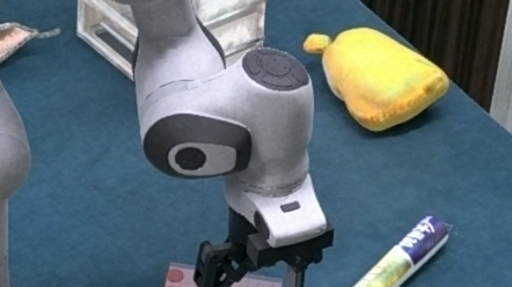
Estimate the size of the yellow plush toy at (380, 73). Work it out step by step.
Physical span ≈ 14.7 cm
Edge pixels: (346, 31), (415, 115)
Span in pixels = √((415 − 346)² + (115 − 31)²) = 109 px
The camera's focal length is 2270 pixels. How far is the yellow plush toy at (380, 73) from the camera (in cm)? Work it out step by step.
Depth = focal length × physical span / span in pixels = 2270 × 14.7 / 109 = 306.1 cm
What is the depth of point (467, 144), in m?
2.91
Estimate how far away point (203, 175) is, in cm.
234.4
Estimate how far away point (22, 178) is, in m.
2.24
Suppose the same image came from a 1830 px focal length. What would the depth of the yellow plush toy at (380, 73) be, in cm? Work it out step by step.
Depth = focal length × physical span / span in pixels = 1830 × 14.7 / 109 = 246.8 cm
